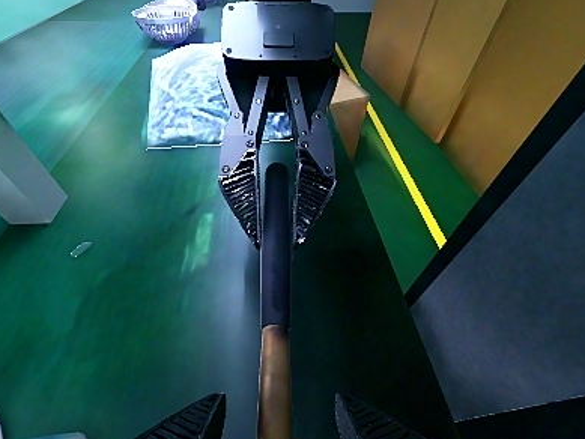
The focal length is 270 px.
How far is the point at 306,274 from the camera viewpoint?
242mm

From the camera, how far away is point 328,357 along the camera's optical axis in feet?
0.629

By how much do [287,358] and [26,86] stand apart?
707 millimetres

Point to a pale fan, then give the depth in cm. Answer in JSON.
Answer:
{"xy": [188, 6], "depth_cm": 71.6}

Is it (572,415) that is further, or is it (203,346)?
(203,346)

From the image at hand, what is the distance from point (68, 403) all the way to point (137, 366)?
0.149ft

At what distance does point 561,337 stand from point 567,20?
1.576 meters

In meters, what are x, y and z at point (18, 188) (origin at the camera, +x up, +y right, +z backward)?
(0.028, -0.255, -0.238)

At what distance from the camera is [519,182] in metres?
0.170

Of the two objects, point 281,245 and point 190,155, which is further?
point 190,155

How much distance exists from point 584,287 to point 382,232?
1225mm

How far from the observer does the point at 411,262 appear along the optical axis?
3.938 feet

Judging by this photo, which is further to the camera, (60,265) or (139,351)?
(60,265)

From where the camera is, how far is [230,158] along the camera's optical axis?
0.609 ft

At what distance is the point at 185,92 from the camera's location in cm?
43.9

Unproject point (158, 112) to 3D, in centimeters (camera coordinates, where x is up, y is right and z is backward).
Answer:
(16.4, -21.0, -42.2)

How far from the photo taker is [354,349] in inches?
7.75

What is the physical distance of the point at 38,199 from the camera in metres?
0.258
